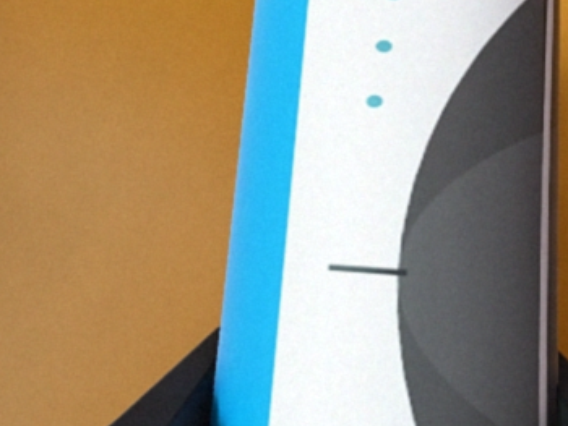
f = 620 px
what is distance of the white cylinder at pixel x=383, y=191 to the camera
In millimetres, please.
72 millimetres
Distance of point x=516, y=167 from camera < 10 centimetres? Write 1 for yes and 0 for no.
1
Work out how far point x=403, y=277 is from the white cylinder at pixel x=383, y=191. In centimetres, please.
1.0 centimetres
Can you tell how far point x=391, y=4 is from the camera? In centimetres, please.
7.4 centimetres
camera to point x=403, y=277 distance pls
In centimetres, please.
7.1 centimetres
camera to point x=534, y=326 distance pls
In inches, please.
3.0 inches
